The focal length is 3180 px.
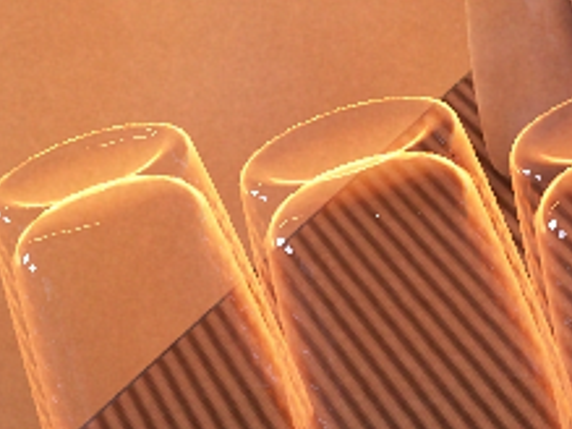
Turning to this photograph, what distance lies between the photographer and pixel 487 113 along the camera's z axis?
3.454 feet

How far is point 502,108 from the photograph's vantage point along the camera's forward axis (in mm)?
1042

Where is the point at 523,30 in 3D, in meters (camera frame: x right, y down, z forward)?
(0.077, -0.059, 1.026)

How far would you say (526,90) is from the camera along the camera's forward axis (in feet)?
3.387

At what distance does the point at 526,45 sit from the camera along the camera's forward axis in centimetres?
102.7

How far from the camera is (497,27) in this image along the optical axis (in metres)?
1.033

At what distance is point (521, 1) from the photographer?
40.34 inches

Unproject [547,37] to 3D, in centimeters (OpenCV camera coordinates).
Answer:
(8.4, -5.7, 102.4)

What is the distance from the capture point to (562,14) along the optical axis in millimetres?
1021

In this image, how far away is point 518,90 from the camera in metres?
1.034

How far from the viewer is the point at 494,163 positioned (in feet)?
3.486
